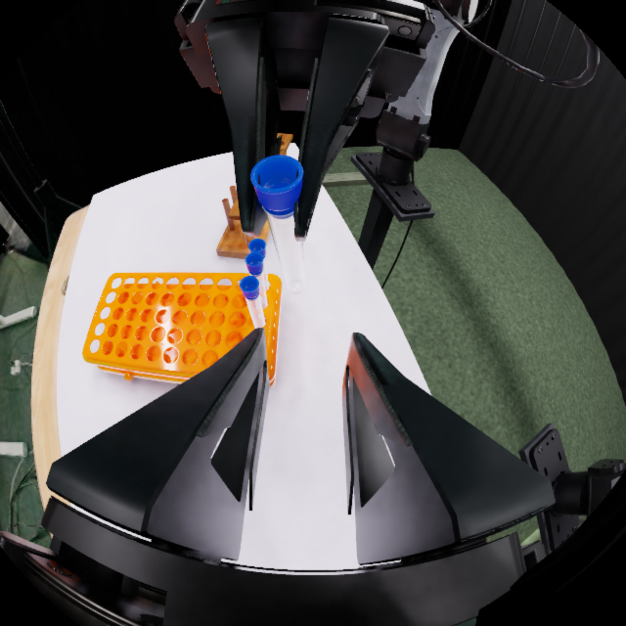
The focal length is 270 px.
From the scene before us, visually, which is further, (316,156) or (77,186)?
(77,186)

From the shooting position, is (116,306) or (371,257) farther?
(371,257)

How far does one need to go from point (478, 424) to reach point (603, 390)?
1057 mm

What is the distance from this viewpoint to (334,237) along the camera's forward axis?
0.396m

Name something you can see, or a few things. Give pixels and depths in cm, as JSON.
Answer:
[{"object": "orange plastic test tube rack", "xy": [188, 314], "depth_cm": 27.0}]

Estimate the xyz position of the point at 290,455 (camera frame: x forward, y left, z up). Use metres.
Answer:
(0.252, 0.024, -0.148)

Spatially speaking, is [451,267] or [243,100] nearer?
[243,100]

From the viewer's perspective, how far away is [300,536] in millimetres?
210

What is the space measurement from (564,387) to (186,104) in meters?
2.328

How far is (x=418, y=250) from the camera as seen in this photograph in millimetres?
1165

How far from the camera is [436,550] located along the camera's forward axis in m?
0.025

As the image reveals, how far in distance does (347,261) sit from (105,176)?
5.323 ft

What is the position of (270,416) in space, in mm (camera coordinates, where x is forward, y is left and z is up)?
(271, 45, -110)

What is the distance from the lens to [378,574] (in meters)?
0.019

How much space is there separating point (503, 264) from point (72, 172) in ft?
8.141

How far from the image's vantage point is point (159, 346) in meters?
0.250

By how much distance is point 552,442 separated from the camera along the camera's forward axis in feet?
0.790

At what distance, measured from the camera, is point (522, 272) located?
117.0 centimetres
